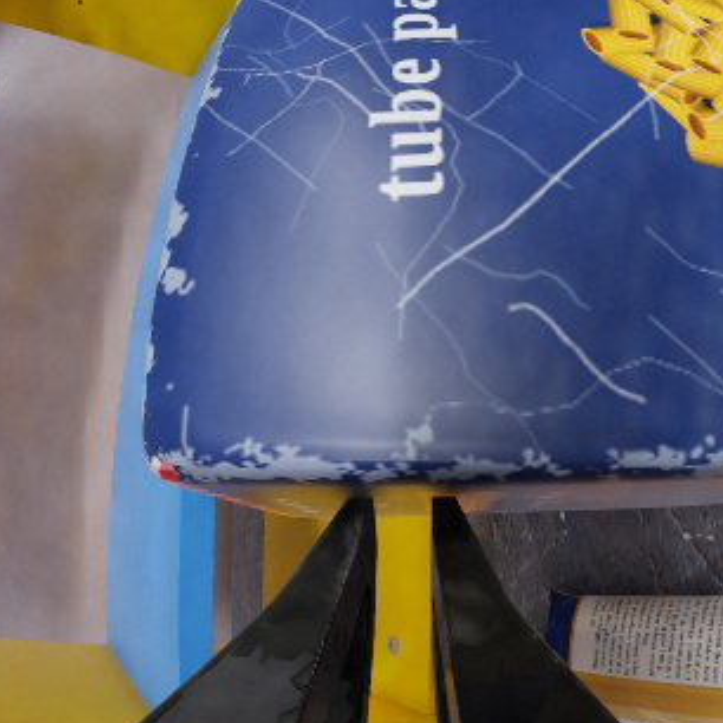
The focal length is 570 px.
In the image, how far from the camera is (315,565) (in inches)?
2.55

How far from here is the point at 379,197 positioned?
0.072 metres

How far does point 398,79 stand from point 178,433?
5.9cm

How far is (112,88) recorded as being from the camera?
0.570 m

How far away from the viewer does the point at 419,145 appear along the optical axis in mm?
74

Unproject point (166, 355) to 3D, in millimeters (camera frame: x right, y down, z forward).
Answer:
(-25, -1, 69)

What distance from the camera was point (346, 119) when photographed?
3.02 inches

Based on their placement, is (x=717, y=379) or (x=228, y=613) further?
(x=228, y=613)

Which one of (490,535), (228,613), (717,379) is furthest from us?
(228,613)

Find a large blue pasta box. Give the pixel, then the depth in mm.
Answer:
(504, 187), 69 mm

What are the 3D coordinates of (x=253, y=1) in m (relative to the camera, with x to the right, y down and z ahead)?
(-0.022, -0.068, 0.092)

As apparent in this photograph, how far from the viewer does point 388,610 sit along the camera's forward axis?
0.290m

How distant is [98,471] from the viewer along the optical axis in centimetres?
48.9

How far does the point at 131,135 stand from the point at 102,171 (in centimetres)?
5.8

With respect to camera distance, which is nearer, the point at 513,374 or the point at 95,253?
the point at 513,374

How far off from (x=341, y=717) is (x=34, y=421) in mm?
497

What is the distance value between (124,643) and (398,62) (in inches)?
13.29

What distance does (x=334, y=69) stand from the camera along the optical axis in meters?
0.080
